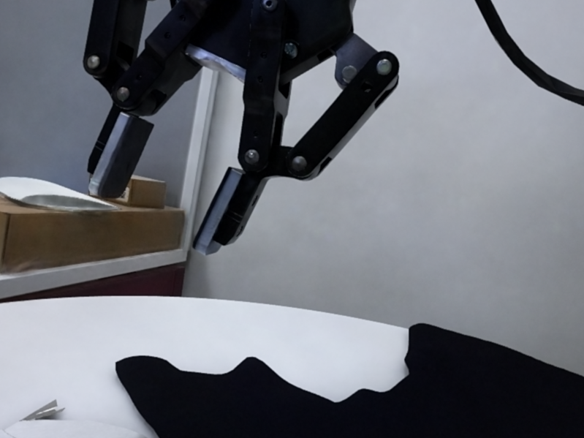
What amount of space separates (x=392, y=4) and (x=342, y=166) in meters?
0.31

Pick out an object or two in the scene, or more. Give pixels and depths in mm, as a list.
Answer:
- white flat package (56, 197): 922 mm

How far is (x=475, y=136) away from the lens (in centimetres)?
97.2

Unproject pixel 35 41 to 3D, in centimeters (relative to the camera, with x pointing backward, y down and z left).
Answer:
(-121.3, -40.6, 58.7)

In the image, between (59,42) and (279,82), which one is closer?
(279,82)

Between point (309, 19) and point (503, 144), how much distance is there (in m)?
0.83

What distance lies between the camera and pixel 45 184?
3.049 feet

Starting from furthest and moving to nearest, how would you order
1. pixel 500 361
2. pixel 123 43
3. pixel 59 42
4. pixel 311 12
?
pixel 59 42
pixel 500 361
pixel 123 43
pixel 311 12

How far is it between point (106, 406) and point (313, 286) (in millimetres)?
699

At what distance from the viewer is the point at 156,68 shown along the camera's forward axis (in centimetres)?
21.8

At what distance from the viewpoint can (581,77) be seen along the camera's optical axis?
919 mm

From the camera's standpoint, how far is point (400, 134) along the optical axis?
1011 millimetres

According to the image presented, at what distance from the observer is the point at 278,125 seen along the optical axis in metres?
0.23

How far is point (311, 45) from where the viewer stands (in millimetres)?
209

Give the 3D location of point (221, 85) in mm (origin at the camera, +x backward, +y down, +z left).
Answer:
(-1119, -278, 147)

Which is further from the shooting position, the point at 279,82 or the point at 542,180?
the point at 542,180

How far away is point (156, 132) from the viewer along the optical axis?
3.678 ft

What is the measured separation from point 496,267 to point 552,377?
36.5 centimetres
